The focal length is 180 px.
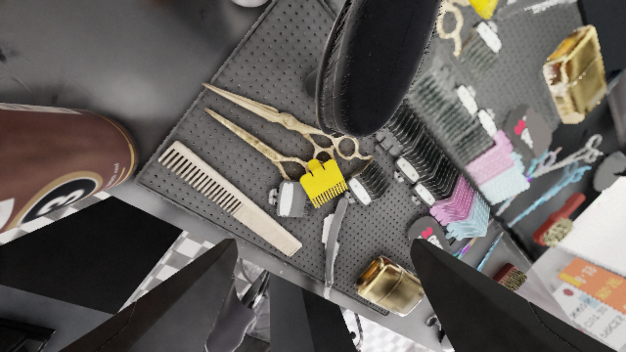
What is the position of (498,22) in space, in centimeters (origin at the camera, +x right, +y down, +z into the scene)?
(10.7, -8.8, 10.6)

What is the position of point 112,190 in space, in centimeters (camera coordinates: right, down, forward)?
(-19.9, 1.4, 18.3)

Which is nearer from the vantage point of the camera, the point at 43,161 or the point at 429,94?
the point at 43,161

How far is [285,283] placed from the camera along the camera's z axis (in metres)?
0.563

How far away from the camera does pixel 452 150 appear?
0.244 m

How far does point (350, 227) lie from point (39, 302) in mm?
353

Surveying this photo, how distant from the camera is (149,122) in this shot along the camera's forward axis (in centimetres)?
17.6

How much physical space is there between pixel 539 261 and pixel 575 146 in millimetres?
382

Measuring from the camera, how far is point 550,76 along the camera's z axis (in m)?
0.110

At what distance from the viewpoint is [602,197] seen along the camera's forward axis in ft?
0.501

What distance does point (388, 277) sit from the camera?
0.261 metres

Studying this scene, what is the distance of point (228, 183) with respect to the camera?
197 mm

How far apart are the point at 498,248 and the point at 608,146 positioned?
0.331 meters

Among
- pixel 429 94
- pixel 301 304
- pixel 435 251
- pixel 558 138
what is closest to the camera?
pixel 435 251

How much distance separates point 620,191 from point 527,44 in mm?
143

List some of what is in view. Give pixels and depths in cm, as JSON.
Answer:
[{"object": "black clipper guard", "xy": [426, 194], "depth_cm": 25.9}, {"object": "black brush", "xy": [354, 71], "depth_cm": 7.8}, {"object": "cream comb", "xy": [282, 241], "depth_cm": 22.9}, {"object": "black rubber mat", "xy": [267, 174], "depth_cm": 20.9}, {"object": "gold scissors", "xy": [234, 128], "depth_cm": 18.3}]

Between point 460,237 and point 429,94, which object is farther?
point 460,237

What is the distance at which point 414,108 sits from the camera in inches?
8.83
